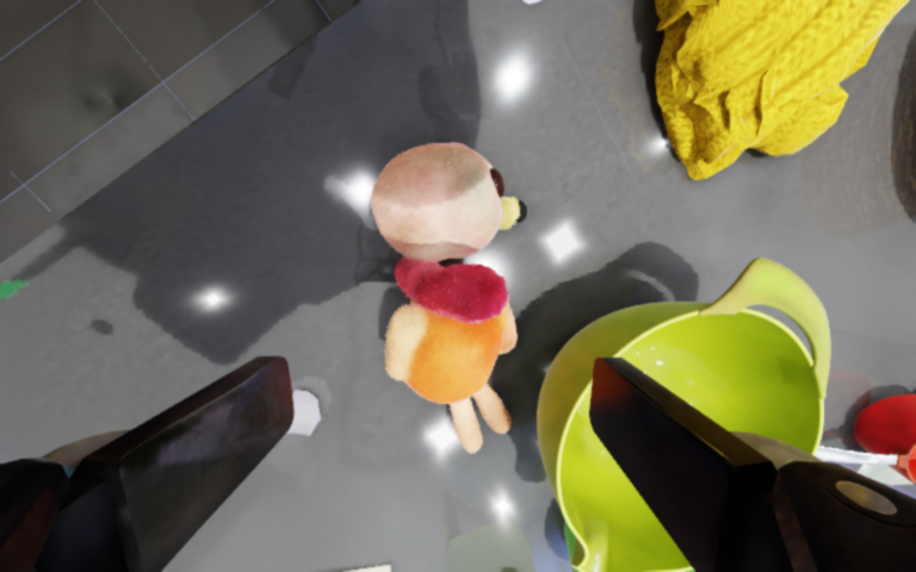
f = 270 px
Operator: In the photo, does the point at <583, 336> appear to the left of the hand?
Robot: no
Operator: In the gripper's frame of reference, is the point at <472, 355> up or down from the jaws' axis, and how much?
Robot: Move 2.9cm down.
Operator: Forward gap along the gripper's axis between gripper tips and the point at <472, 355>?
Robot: That'd be 7.2cm.
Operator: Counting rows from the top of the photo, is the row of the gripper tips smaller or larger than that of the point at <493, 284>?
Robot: The row number is larger for the gripper tips.
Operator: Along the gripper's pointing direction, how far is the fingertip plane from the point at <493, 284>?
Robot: I'd say 5.6cm.
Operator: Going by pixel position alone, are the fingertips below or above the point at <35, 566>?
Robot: The fingertips appear above the point at <35, 566> in the frame.
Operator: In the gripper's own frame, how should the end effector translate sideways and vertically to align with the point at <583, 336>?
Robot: The gripper should go 9.3cm right and 2.6cm down.
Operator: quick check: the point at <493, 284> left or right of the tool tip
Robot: From what I can see, right.
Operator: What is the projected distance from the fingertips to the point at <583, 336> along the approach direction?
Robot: The point at <583, 336>: 9.5cm.
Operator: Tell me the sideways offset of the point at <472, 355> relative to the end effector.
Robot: Roughly 1.4cm right.
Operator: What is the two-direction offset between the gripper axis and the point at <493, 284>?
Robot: You'd move 2.3cm right and 1.8cm up.
